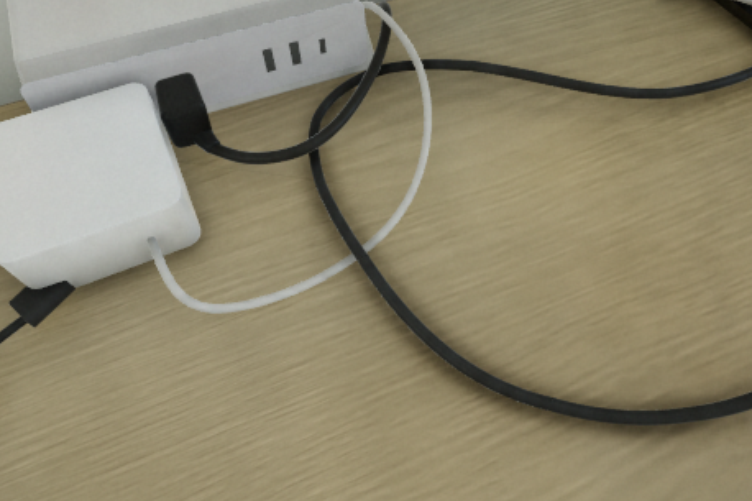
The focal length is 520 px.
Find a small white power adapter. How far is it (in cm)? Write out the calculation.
Pixel: (84, 153)
Edges: (51, 106), (107, 275)
Apparent size = √((107 − 51)² + (275 − 106)²) = 178 px
Actual size ≈ 8.9 cm
Depth = focal length × actual size / apparent size = 520 × 8.9 / 178 = 26.0 cm
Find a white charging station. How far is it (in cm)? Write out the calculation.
Pixel: (189, 59)
Edges: (21, 83), (364, 8)
Apparent size = √((364 − 21)² + (83 − 8)²) = 351 px
Actual size ≈ 17.7 cm
Depth = focal length × actual size / apparent size = 520 × 17.7 / 351 = 26.2 cm
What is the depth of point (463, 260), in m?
0.24
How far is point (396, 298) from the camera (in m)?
0.22
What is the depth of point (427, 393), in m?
0.21
